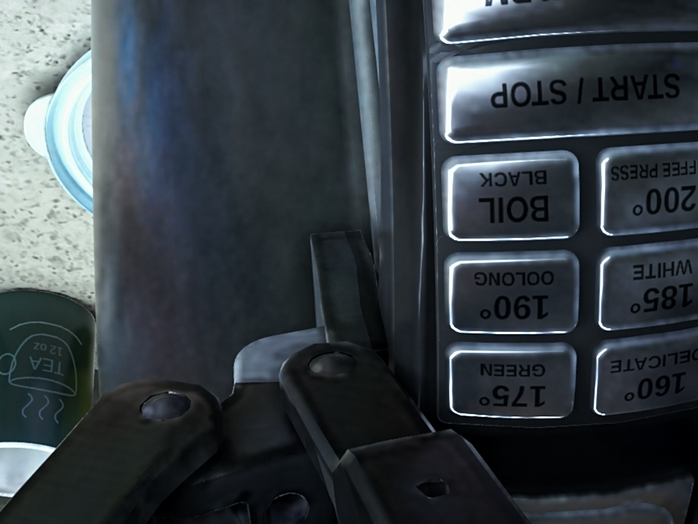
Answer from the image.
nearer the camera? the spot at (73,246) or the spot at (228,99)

spot at (228,99)

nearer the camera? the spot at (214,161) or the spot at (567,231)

spot at (567,231)

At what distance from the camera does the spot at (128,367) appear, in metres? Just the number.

0.201

